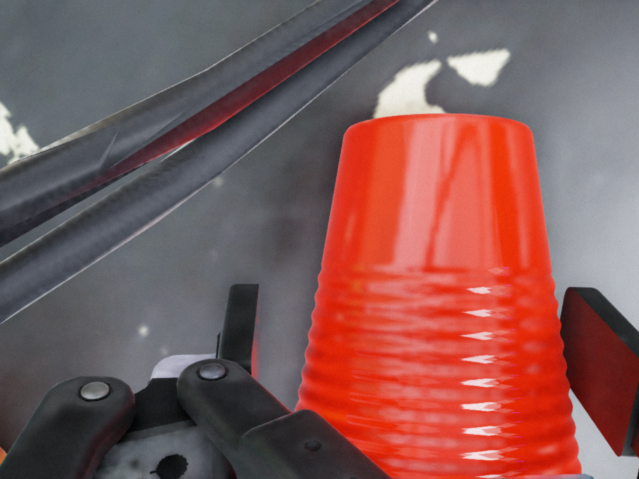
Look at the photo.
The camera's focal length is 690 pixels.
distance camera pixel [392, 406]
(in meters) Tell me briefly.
The estimated depth of pixel [392, 406] from the camera is 0.131 metres.
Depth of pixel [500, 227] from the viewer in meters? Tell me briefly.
From where the picture was taken, pixel [500, 227] is about 0.137 metres away.
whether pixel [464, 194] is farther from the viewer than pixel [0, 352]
No
